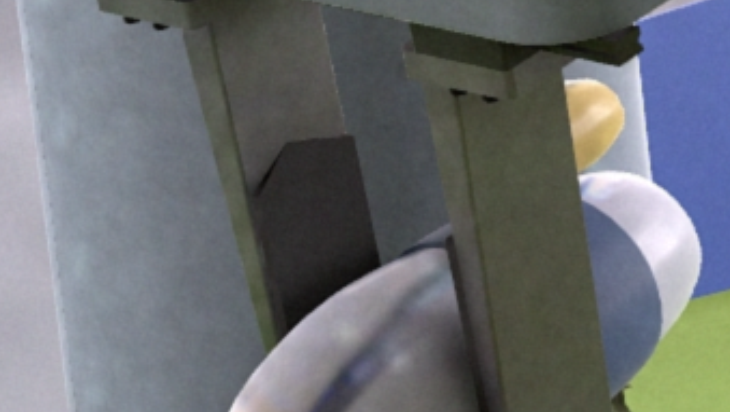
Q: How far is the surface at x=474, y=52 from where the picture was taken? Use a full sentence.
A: Seen from the camera, the surface at x=474, y=52 lies at a depth of 1.13 m.
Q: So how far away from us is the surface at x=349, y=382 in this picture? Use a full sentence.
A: The distance from the camera to the surface at x=349, y=382 comes out to 1.18 m.
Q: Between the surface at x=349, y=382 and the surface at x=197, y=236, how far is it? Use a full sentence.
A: The segment joining the surface at x=197, y=236 and the surface at x=349, y=382 has a length of 0.42 m.
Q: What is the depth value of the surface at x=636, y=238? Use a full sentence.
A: From where the picture was taken, the surface at x=636, y=238 is about 1.23 m away.
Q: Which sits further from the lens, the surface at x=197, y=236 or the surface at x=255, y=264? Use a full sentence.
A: Of the pair the surface at x=255, y=264 and the surface at x=197, y=236, the one farther out is the surface at x=197, y=236.
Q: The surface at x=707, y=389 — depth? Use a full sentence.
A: The surface at x=707, y=389 appears at a camera distance of 1.39 m.
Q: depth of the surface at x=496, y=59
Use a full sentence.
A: The distance between the lens and the surface at x=496, y=59 is 1.13 m.
